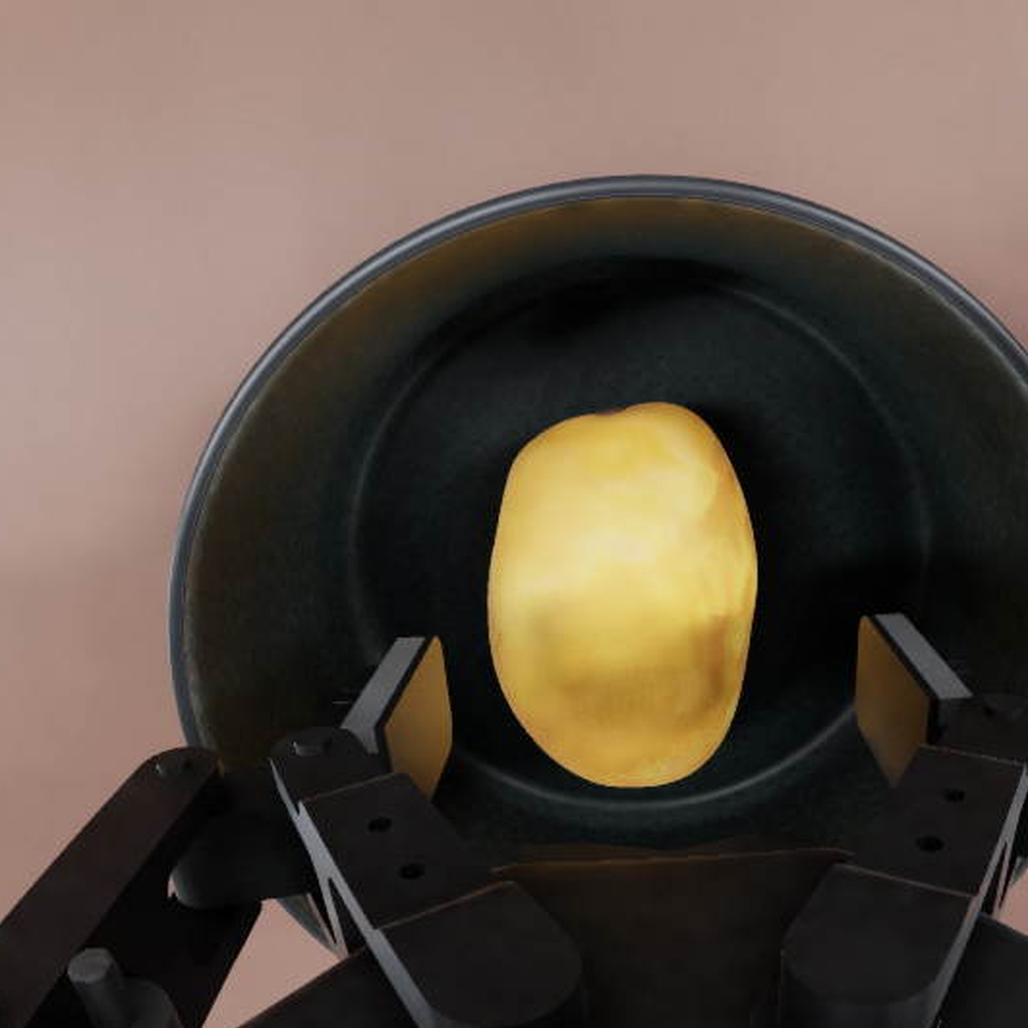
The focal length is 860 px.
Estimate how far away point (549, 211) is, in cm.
12.0
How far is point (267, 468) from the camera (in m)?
0.15
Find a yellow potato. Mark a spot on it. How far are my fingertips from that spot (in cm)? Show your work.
Where the fingertips would meet: pixel (652, 673), depth ~ 15.2 cm
Yellow potato: pixel (611, 526), depth ~ 17.2 cm
Ahead = object depth - fingertip depth = 17.2 - 15.2 = 2.0 cm
Right of the fingertips ~ -0.8 cm
Down from the fingertips ~ -2.7 cm
Total distance = sqrt(ahead**2 + right**2 + down**2) = sqrt(2.0**2 + (-0.8)**2 + (-2.7)**2) = 3.5 cm
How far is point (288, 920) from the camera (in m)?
0.26
